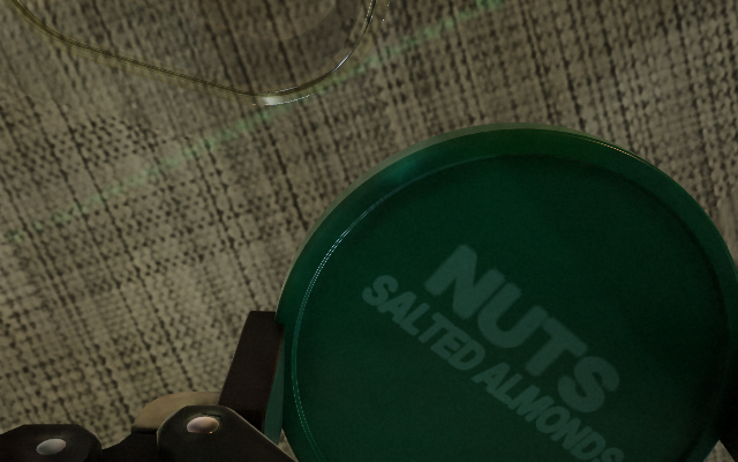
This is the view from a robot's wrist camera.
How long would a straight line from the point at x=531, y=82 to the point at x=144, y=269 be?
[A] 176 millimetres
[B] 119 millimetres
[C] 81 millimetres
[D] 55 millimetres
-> B
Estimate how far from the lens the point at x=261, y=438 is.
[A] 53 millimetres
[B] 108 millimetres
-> B
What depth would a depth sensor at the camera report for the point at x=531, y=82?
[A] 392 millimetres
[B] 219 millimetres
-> B
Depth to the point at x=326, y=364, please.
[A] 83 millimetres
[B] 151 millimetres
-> B
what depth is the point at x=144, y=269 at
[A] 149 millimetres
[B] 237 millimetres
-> B
